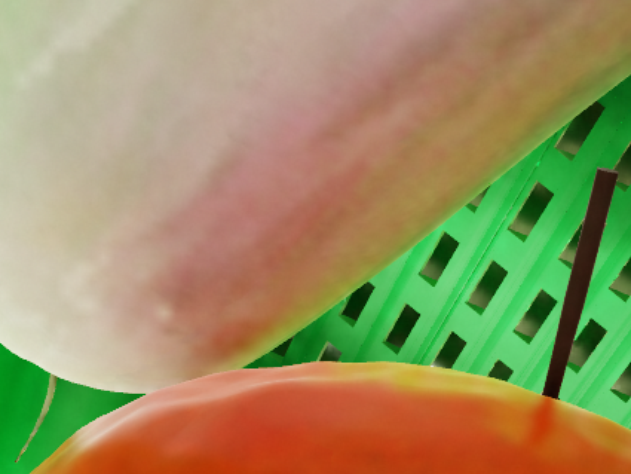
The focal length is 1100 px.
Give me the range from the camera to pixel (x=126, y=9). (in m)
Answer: 0.077 meters
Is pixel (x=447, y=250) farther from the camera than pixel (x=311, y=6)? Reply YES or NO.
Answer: YES
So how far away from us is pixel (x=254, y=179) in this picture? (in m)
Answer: 0.080 meters
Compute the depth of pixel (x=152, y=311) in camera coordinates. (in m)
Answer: 0.092 meters
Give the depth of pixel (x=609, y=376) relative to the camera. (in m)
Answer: 0.130 meters
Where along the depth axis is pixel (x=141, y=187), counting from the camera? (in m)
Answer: 0.083 meters
